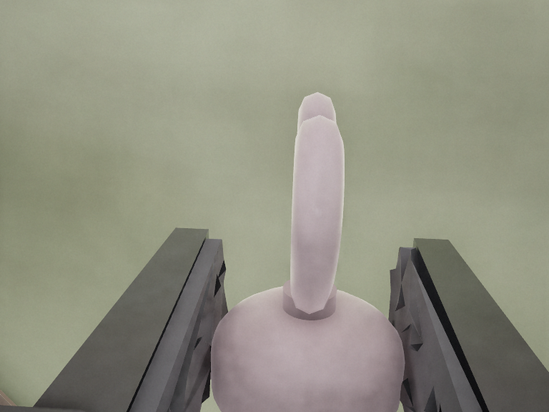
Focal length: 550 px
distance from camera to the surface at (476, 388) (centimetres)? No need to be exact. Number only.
4
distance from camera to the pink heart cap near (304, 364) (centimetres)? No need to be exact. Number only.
5
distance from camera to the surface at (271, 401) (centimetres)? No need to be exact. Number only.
5
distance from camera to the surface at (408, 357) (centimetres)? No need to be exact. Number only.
6
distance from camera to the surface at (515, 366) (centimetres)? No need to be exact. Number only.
5
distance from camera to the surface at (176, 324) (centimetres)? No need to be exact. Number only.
5
